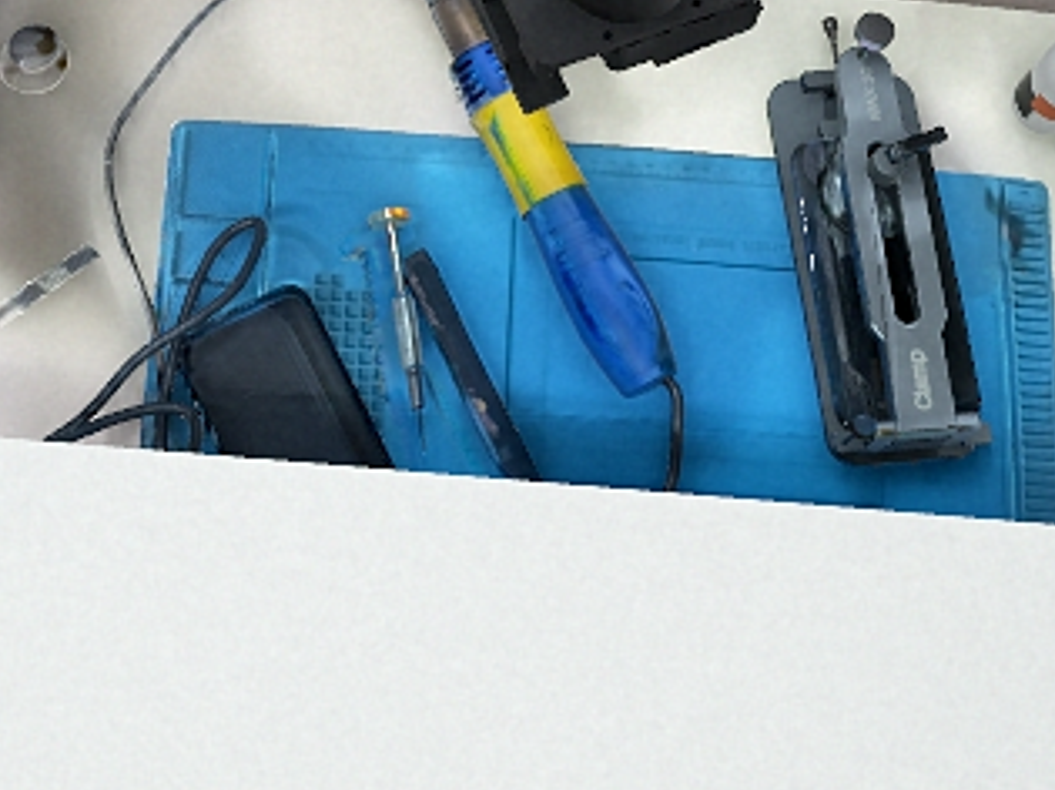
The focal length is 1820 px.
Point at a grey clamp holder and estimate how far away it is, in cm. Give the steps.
Location: (889, 199)
Edge pixels: (794, 255), (930, 231)
Size in the image = √((930 - 794)² + (255 - 231)²) = 138 px
True size ≈ 6.9 cm
Depth = focal length × true size / size in the image = 1820 × 6.9 / 138 = 91.0 cm
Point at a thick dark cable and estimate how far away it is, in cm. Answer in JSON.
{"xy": [222, 239], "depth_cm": 88.9}
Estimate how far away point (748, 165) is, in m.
0.936
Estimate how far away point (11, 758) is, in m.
0.600
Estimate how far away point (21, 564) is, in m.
0.620
